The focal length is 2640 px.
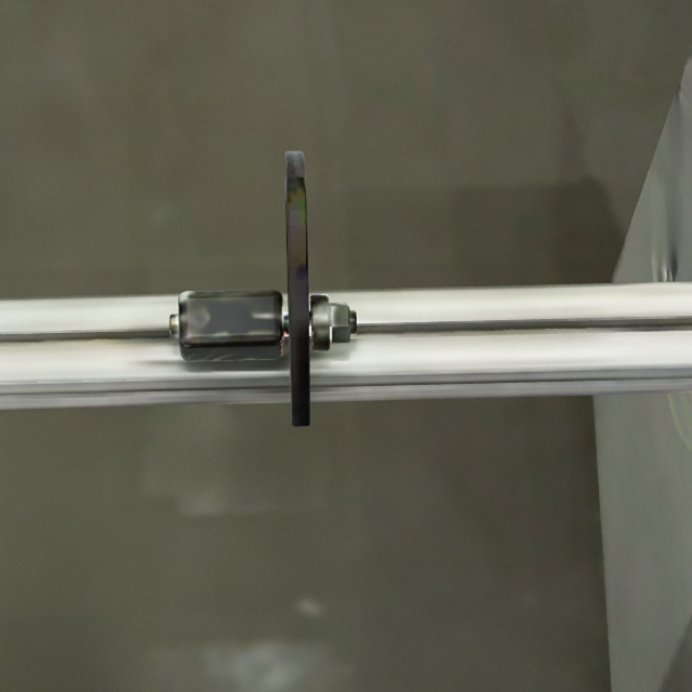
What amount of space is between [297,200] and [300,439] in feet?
3.436

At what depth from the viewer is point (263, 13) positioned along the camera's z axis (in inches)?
87.23

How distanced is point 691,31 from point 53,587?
706 mm

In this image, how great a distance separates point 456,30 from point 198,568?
1.663 ft

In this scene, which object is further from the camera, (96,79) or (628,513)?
(96,79)

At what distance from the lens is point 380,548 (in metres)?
2.075

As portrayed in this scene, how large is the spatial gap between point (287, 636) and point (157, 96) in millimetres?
467

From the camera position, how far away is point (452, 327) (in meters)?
1.189

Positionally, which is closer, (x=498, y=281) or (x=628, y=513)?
(x=628, y=513)

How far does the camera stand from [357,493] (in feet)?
6.853

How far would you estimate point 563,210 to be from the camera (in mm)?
2166

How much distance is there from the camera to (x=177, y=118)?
2.185 m

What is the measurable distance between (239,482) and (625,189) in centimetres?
40.2

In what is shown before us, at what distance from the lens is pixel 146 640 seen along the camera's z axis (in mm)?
2049

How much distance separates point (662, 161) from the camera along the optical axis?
1.704 m

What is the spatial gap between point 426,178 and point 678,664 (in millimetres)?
612

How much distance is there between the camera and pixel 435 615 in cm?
206.0

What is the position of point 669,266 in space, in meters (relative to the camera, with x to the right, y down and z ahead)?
(0.206, -0.051, 1.682)

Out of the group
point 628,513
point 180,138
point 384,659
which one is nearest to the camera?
point 628,513

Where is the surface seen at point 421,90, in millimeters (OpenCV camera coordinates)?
(63, -213, 2197)

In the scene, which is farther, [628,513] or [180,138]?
[180,138]

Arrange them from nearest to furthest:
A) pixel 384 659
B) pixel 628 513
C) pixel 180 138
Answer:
pixel 628 513, pixel 384 659, pixel 180 138

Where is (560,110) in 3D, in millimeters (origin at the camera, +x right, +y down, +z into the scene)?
(178, -195, 2193)
